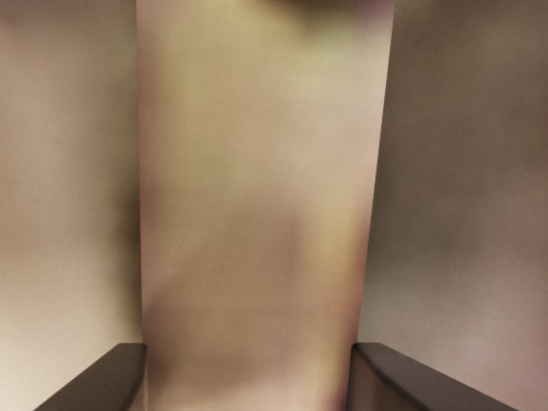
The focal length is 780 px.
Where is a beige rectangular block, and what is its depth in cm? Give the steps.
Position in the image: (300, 77)
Endpoints: (141, 269), (364, 269)
Apparent size = 364 - 141 = 223 px
Real size: about 2.9 cm
Distance from the camera = focal length * real size / apparent size = 780 * 2.9 / 223 = 10.1 cm
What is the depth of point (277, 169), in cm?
9.7
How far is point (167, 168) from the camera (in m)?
0.097
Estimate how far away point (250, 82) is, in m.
0.094
